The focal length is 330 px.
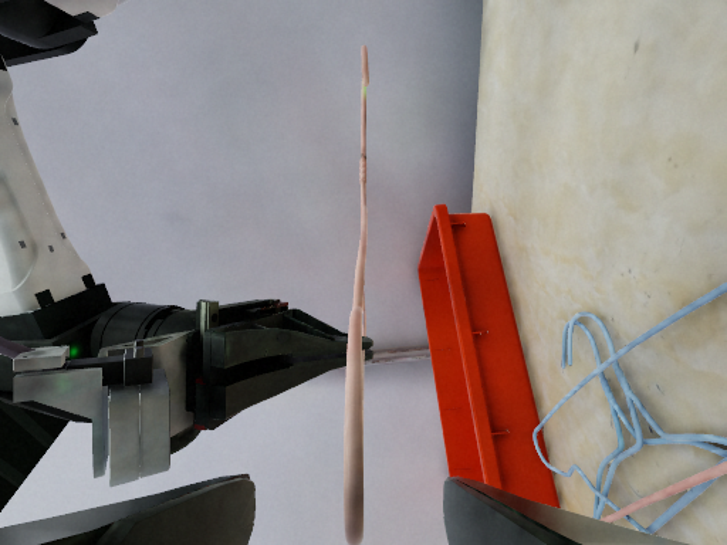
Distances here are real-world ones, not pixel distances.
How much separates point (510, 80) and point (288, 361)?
14.95 inches

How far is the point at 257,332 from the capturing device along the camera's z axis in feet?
0.708

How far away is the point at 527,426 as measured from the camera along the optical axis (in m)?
0.387

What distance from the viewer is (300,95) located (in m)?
0.538

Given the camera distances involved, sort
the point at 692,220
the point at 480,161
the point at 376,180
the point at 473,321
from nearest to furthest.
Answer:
the point at 692,220 → the point at 473,321 → the point at 480,161 → the point at 376,180

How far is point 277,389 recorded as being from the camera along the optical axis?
22.8 centimetres

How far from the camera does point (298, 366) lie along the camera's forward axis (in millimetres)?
236

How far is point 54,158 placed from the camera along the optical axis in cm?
57.6

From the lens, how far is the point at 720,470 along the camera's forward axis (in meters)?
0.159

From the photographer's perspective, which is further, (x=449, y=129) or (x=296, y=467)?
(x=296, y=467)

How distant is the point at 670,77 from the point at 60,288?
429 mm

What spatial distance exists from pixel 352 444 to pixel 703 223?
0.725 ft

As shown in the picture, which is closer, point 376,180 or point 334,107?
point 334,107

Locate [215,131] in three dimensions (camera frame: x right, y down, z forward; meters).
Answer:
(-0.253, -0.241, 0.563)

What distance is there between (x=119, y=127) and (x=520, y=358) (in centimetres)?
71.1

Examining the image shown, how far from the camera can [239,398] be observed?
0.205 meters

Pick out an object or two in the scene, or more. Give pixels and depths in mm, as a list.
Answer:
- pink hanger [695,481]: 173 mm
- blue hanger [616,409]: 245 mm

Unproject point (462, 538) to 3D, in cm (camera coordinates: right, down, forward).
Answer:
(2.2, 5.8, 7.3)
